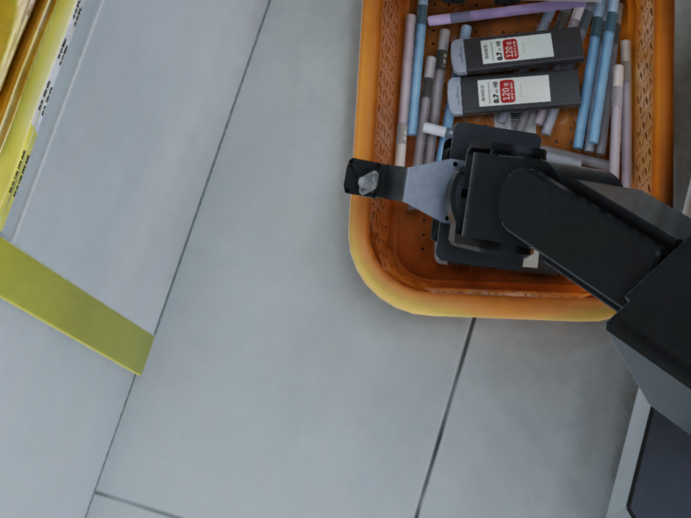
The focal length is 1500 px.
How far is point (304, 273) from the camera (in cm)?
124.9
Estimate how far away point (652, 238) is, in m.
0.862
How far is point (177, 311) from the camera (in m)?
1.248
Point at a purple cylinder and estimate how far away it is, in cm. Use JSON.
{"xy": [437, 19], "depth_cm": 128.1}
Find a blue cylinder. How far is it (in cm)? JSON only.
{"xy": [412, 115], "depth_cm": 126.2}
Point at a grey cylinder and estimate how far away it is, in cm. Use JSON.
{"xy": [416, 154], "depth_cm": 125.4}
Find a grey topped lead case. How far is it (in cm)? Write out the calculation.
Pixel: (502, 57)
Opposite edges: (451, 58), (582, 43)
Size in the image = sqrt((582 - 451)^2 + (58 - 43)^2) = 132 px
Physical size: about 11.0 cm
Distance = focal length * physical size / size in the image = 1500 * 11.0 / 132 = 125.0 cm
